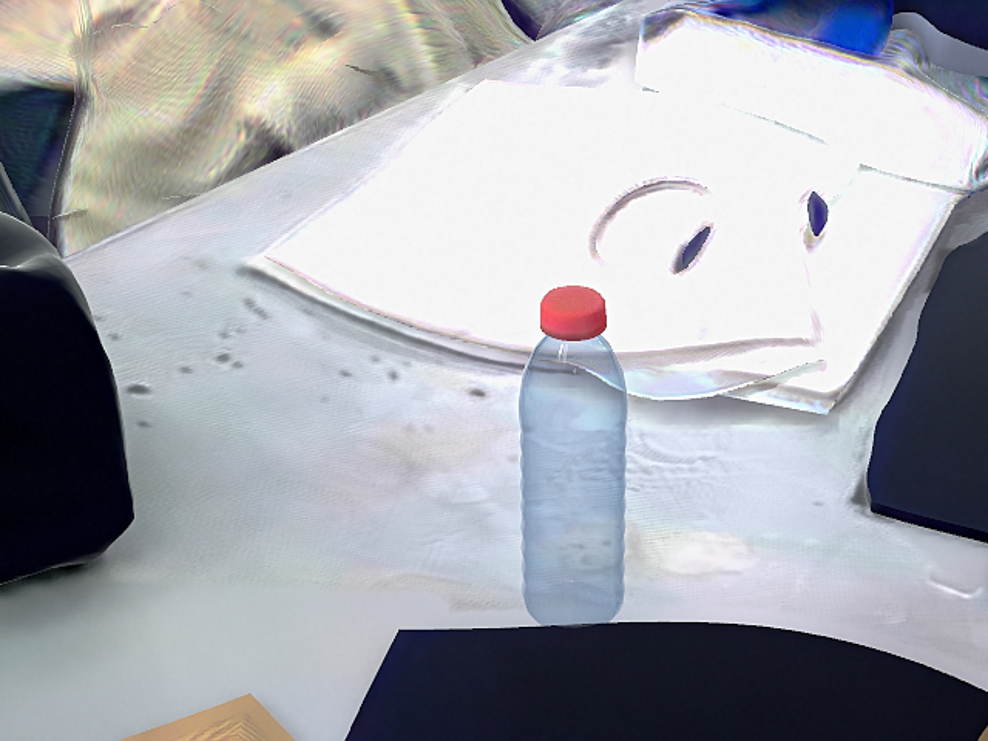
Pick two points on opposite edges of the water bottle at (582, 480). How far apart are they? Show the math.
Actual size ≈ 6.5 cm
Edge pixels: (520, 480), (626, 480)
Size in the image = 626 - 520 = 106 px
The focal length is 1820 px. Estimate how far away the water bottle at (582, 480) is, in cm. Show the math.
Distance = focal length × actual size / size in the image = 1820 × 6.5 / 106 = 111.6 cm
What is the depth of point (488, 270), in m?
1.54
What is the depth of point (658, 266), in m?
1.57
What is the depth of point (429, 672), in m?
1.11
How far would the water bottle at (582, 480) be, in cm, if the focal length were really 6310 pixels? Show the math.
Distance = focal length × actual size / size in the image = 6310 × 6.5 / 106 = 386.9 cm
